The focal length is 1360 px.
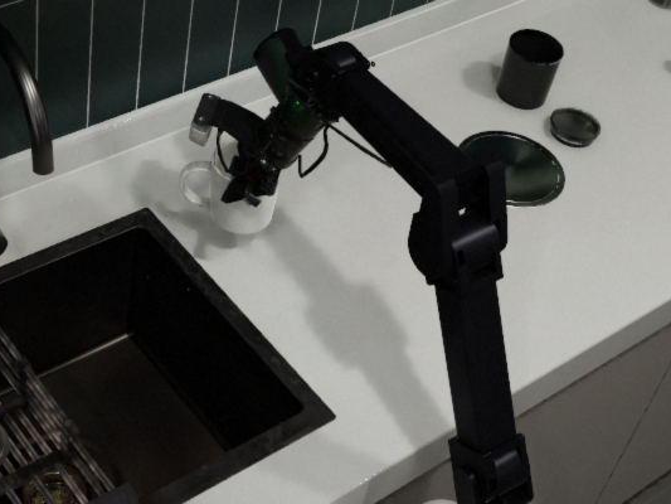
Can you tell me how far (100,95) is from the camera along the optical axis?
70.12 inches

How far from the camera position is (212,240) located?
70.03 inches

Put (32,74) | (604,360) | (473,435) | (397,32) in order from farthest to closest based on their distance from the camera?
(397,32), (604,360), (473,435), (32,74)

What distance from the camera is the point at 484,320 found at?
1.419 meters

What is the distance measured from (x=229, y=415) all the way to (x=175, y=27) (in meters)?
0.515

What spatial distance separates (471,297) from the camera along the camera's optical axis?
1.403 m

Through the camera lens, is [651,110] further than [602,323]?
Yes

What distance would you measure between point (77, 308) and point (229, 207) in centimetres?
27.4

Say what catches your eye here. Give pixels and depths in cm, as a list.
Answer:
- black beaker (525, 85): 204.6 cm

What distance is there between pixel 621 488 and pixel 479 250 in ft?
3.854

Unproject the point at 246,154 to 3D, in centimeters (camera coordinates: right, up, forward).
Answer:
(-10.5, 11.4, 159.4)

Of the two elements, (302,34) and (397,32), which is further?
(397,32)

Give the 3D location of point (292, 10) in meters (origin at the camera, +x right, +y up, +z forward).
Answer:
(-0.061, 0.342, 1.928)

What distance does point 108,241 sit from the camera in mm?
1750

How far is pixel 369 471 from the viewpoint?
156.3cm

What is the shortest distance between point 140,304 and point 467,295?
0.620 meters

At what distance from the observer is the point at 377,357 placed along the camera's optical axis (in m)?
1.686

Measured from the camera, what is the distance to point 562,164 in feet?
6.584
